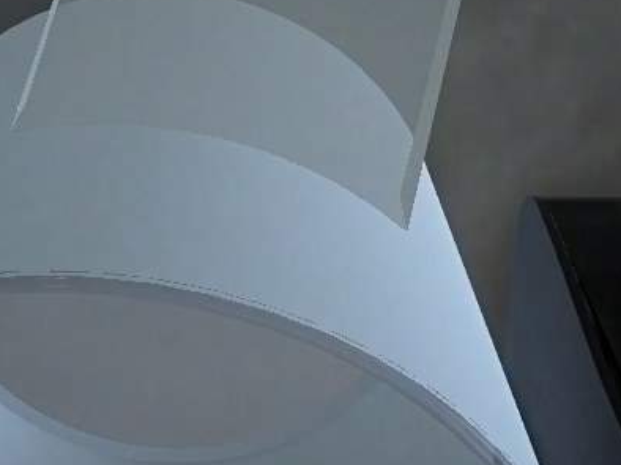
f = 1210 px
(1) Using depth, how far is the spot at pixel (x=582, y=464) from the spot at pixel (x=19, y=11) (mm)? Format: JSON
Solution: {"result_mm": 66}
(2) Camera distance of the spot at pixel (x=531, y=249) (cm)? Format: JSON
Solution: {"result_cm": 6.4}
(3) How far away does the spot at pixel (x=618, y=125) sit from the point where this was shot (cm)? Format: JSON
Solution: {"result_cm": 10.5}
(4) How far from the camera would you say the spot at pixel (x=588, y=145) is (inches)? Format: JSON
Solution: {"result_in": 4.2}
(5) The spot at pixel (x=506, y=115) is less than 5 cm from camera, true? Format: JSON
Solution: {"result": false}
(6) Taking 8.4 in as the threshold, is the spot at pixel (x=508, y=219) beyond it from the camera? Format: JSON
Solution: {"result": false}
